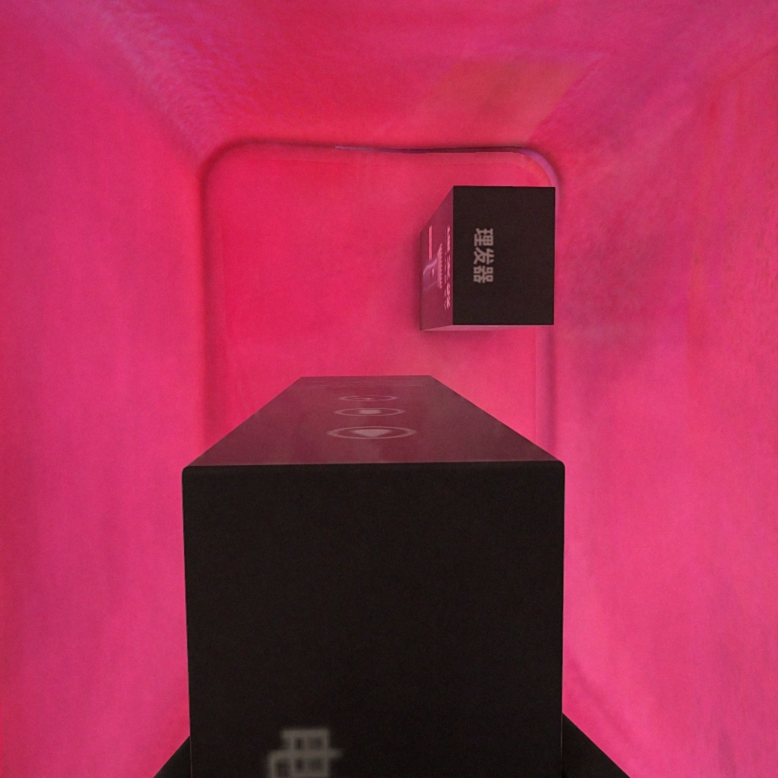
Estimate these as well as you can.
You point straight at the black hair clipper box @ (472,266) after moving 6 centimetres to the right and 1 centimetre up.
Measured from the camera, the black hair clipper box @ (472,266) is 42 centimetres away.
